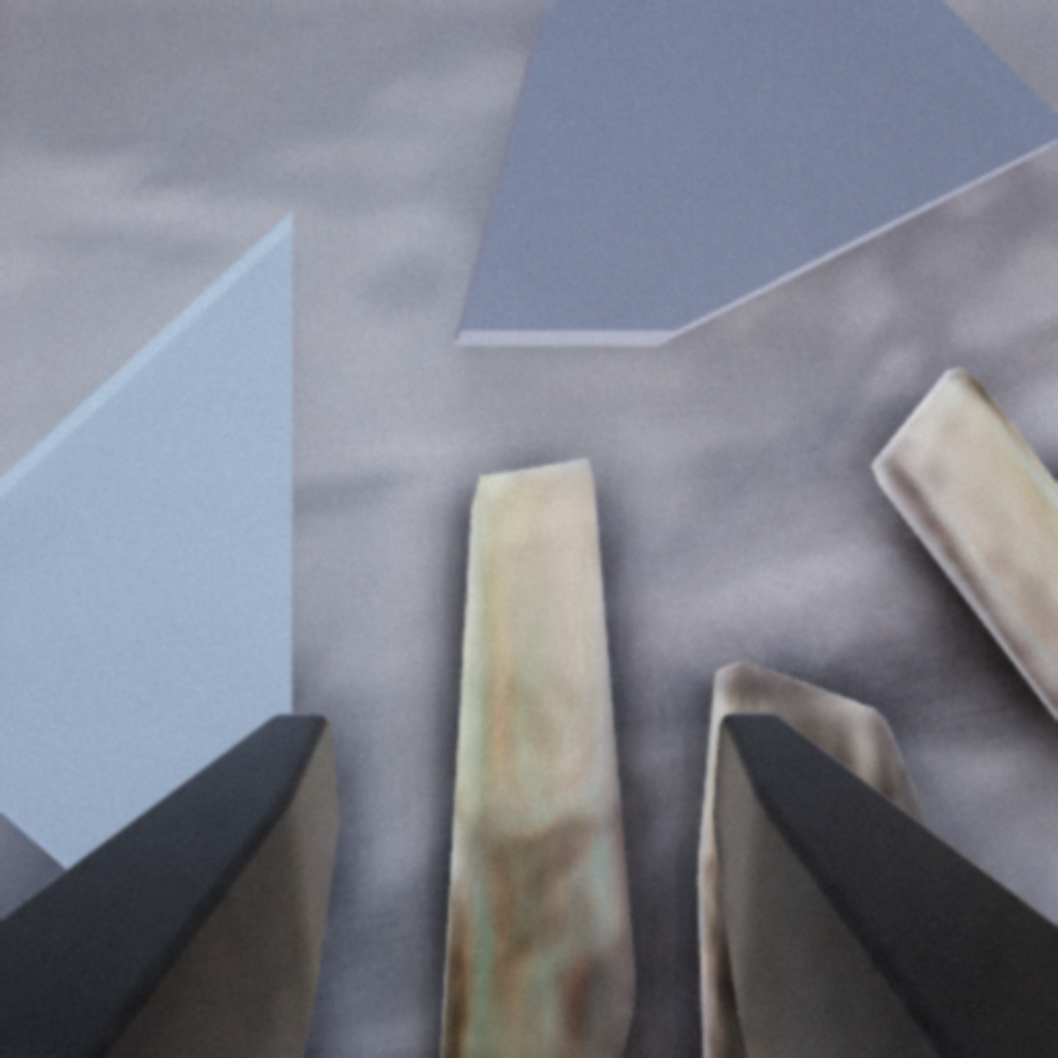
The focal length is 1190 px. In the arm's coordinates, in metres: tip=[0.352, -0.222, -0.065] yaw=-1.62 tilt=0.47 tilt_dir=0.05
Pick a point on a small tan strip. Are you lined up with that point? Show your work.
Small tan strip: at (976, 492)
Where the gripper would land: (533, 753)
Error right in the image ≈ 0.041 m
Error up in the image ≈ 0.023 m
Image right, in the arm's axes = (cos(yaw), sin(yaw)) = (cos(-1.62), sin(-1.62)) = (-0.049, -0.999)
Image up, in the arm's axes = (-sin(yaw), cos(yaw)) = (0.999, -0.049)
Move = error right * image right + error up * image up = 0.041 * (-0.049, -0.999) + 0.023 * (0.999, -0.049) = (0.021, -0.042) m
Target = tip + move = (0.352, -0.222) + (0.021, -0.042) = (0.373, -0.264) m
Distance to move = sqrt(0.021^2 + (-0.042)^2) = 0.047 m
Lined up (within 0.02 m)? 0.047 >= 0.02, so no
